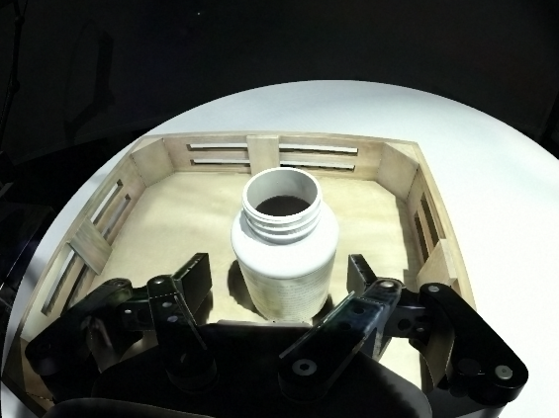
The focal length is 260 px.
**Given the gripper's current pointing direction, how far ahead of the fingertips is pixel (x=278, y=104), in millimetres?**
300

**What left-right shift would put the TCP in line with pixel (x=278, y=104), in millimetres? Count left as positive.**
+22

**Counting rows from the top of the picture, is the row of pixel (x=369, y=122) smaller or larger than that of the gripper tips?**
smaller

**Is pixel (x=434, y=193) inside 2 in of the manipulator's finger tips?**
no

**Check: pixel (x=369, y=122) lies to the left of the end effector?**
no

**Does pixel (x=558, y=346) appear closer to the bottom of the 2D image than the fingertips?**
yes

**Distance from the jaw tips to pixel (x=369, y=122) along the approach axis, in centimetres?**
24.7

